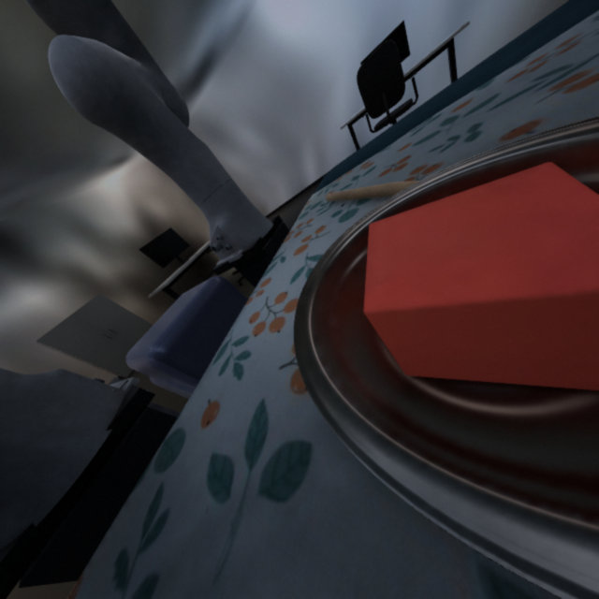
[request] So how far away from us is the wooden stick seen at (387,190) in this picture?
[reply] Close to 23.4 cm.
[request] checking depth order, the point at (132,562) or the point at (382,238) nearer the camera?
[reply] That would be the point at (382,238).
[request] Would the point at (45,417) be more than 9 cm from the camera in this shot? True or false?
[reply] True
[request] Along the viewing direction, how far away is the point at (202,519)?
[reply] Roughly 10.3 cm from the viewpoint.
[request] What is the distance between the wooden stick seen at (387,190) and the point at (382,238), measured point to point?
[reply] That's roughly 21.4 cm.
[request] Which is nearer to the camera, would you say: the point at (182,553) or the point at (81,547)?
[reply] That's the point at (182,553).
[request] Range to the point at (417,381)?
[reply] Around 8.1 cm.
[request] Based on this photo, what's the distance between the point at (417,381) and the point at (202,519)?
[reply] The distance is about 14.0 cm.
